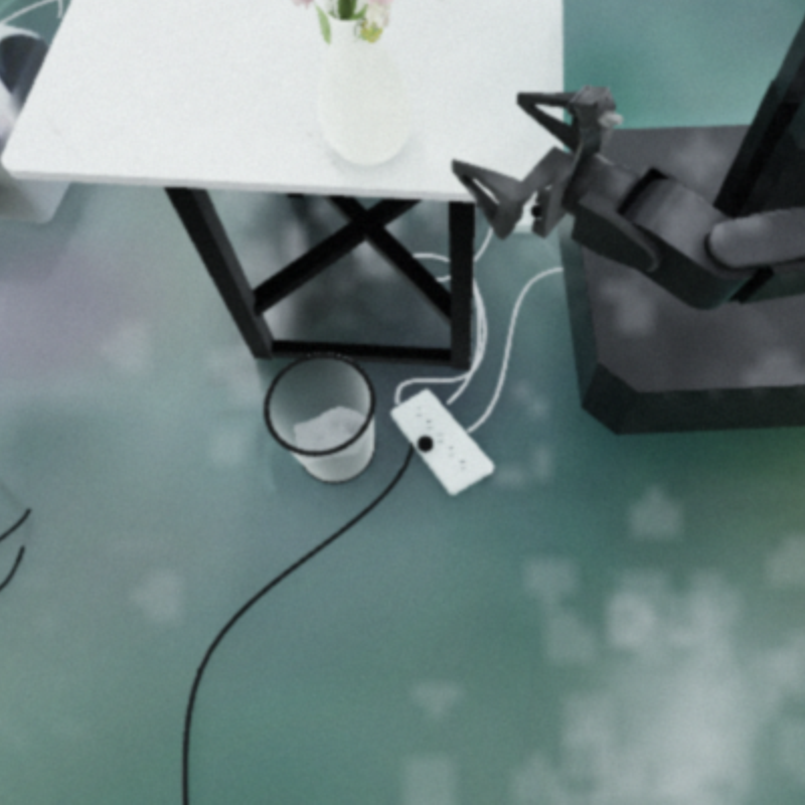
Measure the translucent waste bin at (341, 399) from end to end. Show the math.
Physical size: about 18.5 cm
Edges: (263, 418), (371, 418)
Size in pixels = 371 - 263 = 108 px
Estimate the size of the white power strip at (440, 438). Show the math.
Physical size: about 21.6 cm
Edges: (409, 398), (474, 482)
Size in pixels = sqrt((474 - 409)^2 + (482 - 398)^2) = 106 px
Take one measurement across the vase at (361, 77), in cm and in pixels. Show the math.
Physical size: about 9.2 cm
Edges: (319, 77), (402, 77)
Size in pixels = 402 - 319 = 83 px
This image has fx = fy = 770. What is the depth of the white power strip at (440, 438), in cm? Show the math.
Distance = focal length * physical size / size in pixels = 770 * 21.6 / 106 = 156.9 cm
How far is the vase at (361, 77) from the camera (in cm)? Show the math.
Distance = focal length * physical size / size in pixels = 770 * 9.2 / 83 = 85.3 cm
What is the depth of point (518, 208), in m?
0.637
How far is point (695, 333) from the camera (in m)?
1.387
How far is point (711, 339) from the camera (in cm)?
138.1
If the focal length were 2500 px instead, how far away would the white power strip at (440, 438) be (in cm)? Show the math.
Distance = focal length * physical size / size in pixels = 2500 * 21.6 / 106 = 509.4 cm
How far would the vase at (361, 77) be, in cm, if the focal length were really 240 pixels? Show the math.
Distance = focal length * physical size / size in pixels = 240 * 9.2 / 83 = 26.6 cm
